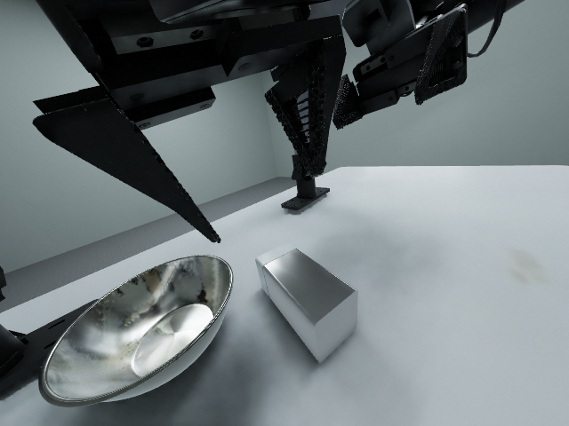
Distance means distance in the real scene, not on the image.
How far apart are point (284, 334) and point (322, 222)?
11.34 inches

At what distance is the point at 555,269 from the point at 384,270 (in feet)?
0.679

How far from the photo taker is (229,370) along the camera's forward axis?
18.0 centimetres

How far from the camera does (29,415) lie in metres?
0.169

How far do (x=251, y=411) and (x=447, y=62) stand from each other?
15.10 inches

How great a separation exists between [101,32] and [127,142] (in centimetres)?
4.7

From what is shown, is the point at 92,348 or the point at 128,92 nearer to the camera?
the point at 128,92

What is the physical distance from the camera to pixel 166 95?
0.094 metres

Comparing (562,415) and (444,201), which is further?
(444,201)

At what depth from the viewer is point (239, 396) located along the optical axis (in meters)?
0.160

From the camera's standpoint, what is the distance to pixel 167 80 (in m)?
0.080

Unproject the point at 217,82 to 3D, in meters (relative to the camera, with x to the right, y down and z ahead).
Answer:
(-0.041, -0.080, 0.107)

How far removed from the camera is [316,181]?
2.773 feet

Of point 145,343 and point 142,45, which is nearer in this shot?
point 142,45

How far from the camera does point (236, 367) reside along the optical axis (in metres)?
0.181

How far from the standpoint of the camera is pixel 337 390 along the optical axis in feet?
0.505

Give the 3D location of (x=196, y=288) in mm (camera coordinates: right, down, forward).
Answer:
(-138, 118, 273)
